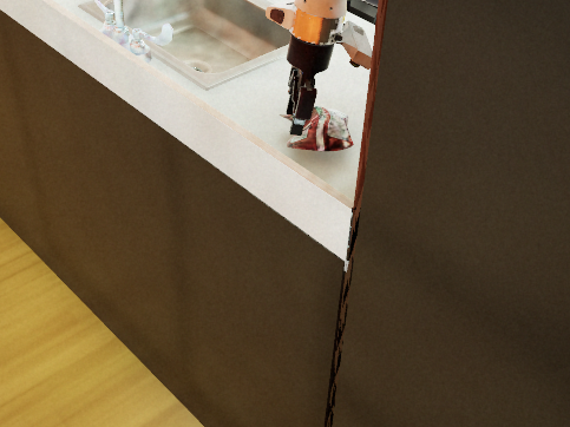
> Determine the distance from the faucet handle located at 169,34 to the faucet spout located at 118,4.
0.14 meters
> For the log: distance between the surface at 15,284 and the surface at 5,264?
0.10 meters
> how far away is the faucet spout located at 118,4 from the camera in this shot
1.62 meters
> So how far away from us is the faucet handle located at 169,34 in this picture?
1.57 meters
